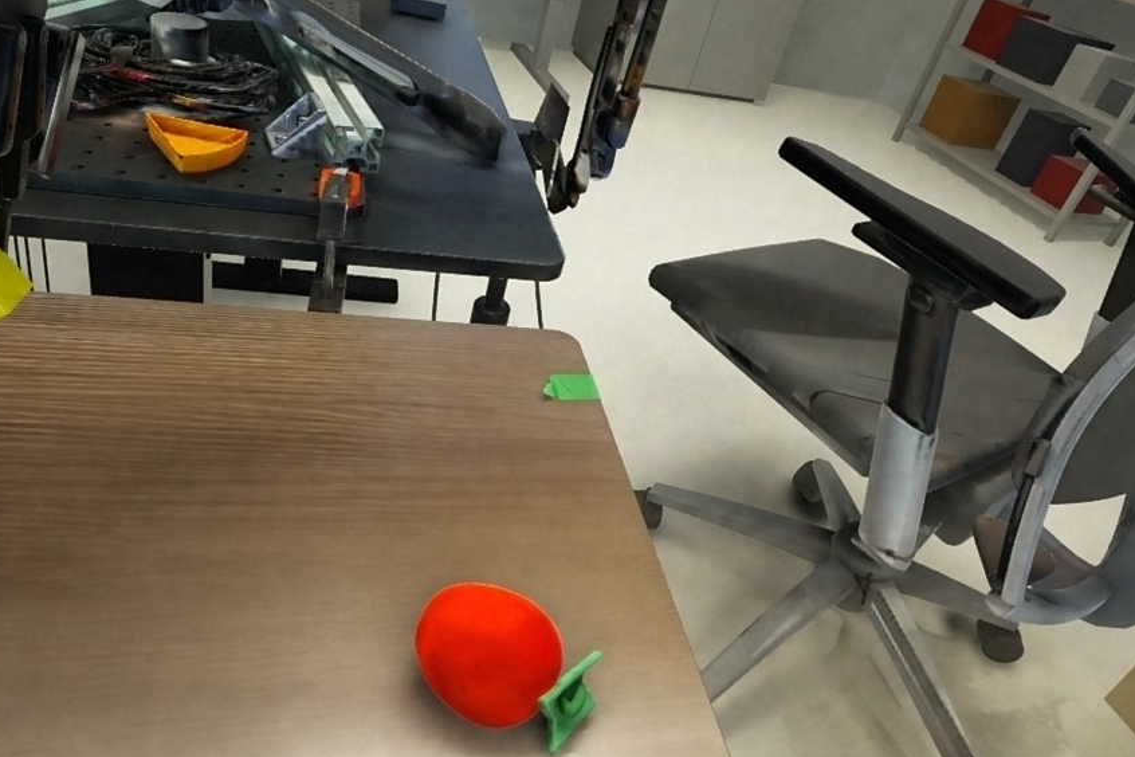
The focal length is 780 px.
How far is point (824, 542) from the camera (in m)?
1.171
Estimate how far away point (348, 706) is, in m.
0.292
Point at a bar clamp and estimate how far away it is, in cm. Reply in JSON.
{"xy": [328, 283], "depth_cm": 54.5}
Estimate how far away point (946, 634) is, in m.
1.326
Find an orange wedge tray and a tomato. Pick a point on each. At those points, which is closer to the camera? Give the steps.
Orange wedge tray: pixel (200, 156), depth ≈ 55.7 cm
Tomato: pixel (511, 640), depth ≈ 28.5 cm
Compare the depths: 28.5 < 55.7
Closer to the camera: tomato
